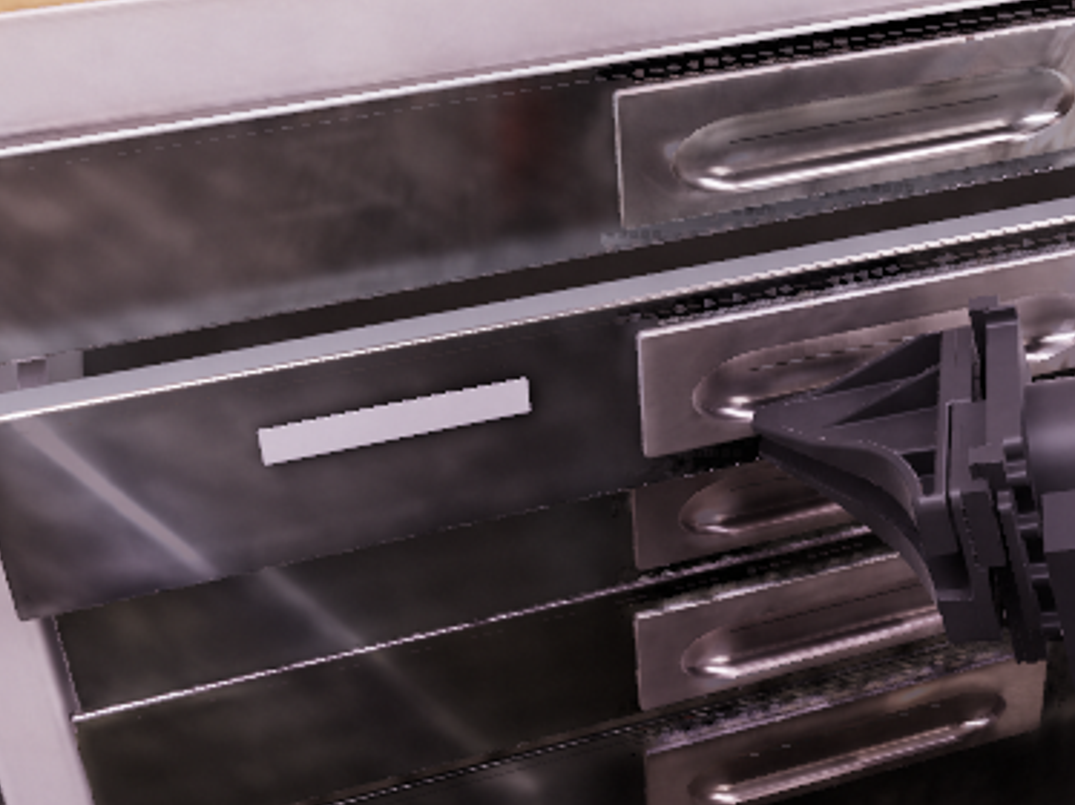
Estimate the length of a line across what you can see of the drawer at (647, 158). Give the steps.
Actual size: about 7.4 cm
Edges: (631, 46), (660, 244)
Size in the image = sqrt((660 - 631)^2 + (244 - 46)^2) = 200 px
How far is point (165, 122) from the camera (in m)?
0.504
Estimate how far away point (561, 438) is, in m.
0.567
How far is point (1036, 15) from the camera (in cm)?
58.4
